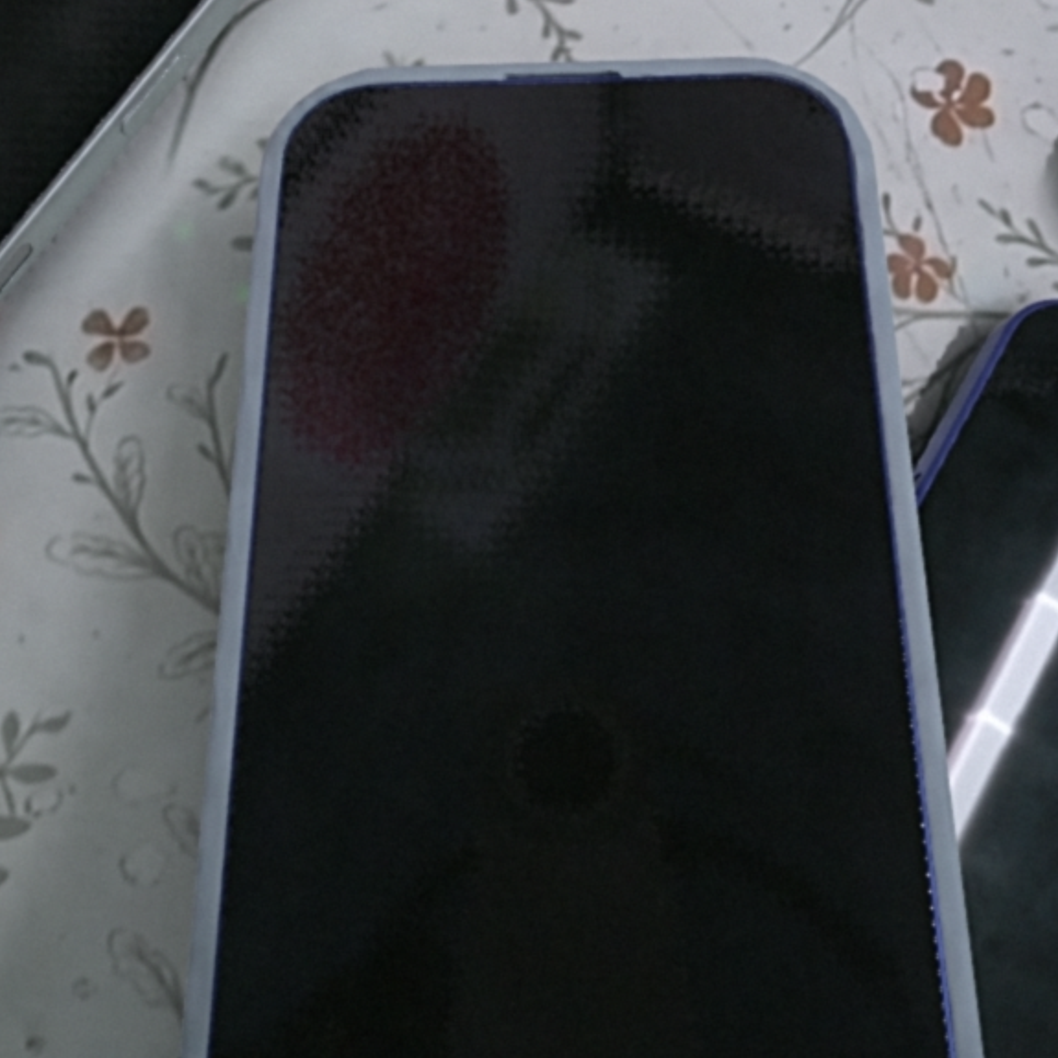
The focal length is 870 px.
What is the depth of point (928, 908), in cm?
8.4
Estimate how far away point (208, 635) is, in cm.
14.1
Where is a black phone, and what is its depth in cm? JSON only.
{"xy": [589, 376], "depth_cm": 9.9}
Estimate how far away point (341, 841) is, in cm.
8.7
